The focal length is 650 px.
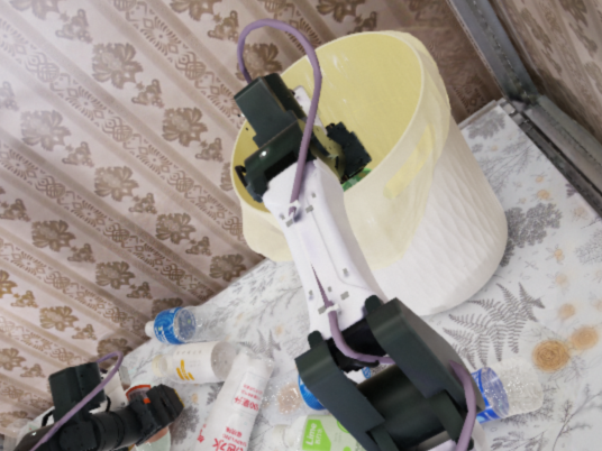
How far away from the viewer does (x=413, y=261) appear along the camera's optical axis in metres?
0.779

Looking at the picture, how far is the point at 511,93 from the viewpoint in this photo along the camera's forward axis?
1022 millimetres

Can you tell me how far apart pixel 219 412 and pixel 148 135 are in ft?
1.370

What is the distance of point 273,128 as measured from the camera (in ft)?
2.203

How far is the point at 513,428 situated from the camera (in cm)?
75.2

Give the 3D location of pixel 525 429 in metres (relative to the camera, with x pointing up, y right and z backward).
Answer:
(-0.228, 0.249, -0.745)

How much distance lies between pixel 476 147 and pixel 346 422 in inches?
24.35

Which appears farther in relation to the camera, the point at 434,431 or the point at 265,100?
the point at 265,100

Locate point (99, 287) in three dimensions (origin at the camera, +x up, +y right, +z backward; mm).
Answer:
(-108, -350, -1109)

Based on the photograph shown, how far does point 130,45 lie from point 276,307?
1.529 feet

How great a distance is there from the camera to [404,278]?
0.804m

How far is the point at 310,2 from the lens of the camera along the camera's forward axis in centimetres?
87.7

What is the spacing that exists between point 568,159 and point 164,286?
26.75 inches

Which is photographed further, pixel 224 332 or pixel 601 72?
pixel 224 332

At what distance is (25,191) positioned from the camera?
94.6 centimetres

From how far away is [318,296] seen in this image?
507 millimetres

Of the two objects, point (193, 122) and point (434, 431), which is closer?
point (434, 431)

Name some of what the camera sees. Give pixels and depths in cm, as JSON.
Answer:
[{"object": "white plastic bottle", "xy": [229, 438], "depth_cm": 92.0}]
